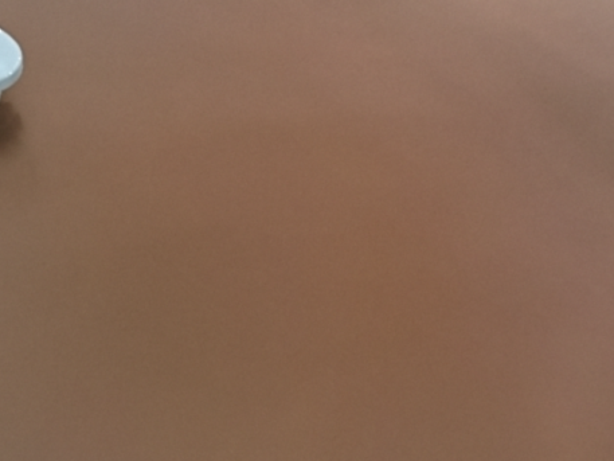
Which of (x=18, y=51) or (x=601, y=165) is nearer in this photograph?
(x=18, y=51)

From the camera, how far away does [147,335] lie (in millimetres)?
259

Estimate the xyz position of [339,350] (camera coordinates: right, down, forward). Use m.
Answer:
(0.012, 0.043, 0.276)

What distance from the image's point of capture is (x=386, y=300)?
0.989ft

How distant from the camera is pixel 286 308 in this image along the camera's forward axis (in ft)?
0.933

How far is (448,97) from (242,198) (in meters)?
0.176

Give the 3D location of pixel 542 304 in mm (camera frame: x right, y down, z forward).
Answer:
(102, 32, 325)

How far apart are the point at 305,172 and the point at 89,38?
0.437 ft

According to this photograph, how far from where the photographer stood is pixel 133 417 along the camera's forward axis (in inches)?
9.30

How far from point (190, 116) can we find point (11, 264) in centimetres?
12.0

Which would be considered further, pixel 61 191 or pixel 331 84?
pixel 331 84

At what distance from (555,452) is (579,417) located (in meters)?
0.022

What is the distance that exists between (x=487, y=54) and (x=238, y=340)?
1.058 feet

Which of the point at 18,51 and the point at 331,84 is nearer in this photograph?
the point at 18,51

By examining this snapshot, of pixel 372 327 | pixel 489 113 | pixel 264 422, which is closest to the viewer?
pixel 264 422

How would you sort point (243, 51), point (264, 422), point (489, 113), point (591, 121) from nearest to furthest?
point (264, 422), point (243, 51), point (489, 113), point (591, 121)

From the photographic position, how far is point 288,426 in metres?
0.247

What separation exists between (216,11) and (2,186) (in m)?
0.197

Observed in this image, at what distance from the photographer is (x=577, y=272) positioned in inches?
13.75

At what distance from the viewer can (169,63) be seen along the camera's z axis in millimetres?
386

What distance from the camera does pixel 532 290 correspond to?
0.330 metres

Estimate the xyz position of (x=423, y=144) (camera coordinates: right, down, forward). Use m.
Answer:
(0.062, -0.046, 0.396)

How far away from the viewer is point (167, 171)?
32.4cm
